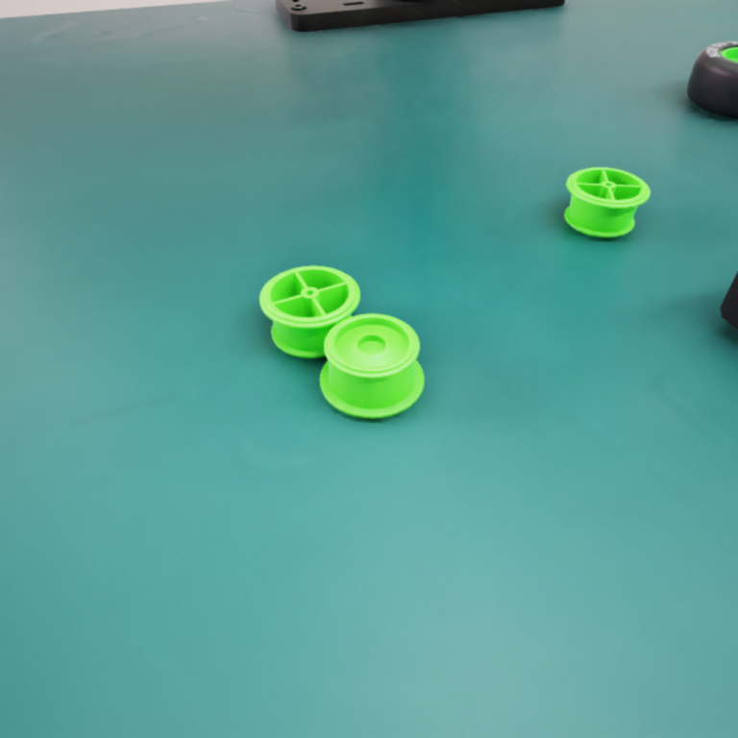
Give the 3D distance separating the spot at (x=592, y=190) and the green wheel hub at (x=361, y=387).
a: 0.199 m b: 0.125 m
Answer: b
From the spot at (x=431, y=83), how far is the spot at (x=188, y=107)?
a: 0.026 m b: 0.129 m c: 0.044 m d: 0.075 m
Answer: b
Distance from the spot at (x=504, y=216) to the spot at (x=321, y=351)?
a: 0.049 m b: 0.101 m c: 0.432 m d: 0.209 m
Answer: b
Estimate how far from the lens the green wheel hub at (x=361, y=387) is.
a: 0.156 m b: 0.271 m c: 0.471 m d: 0.090 m
Answer: a
Find which of the spot at (x=431, y=83) and the spot at (x=592, y=190) lies farther from the camera.
a: the spot at (x=592, y=190) b: the spot at (x=431, y=83)
Answer: b
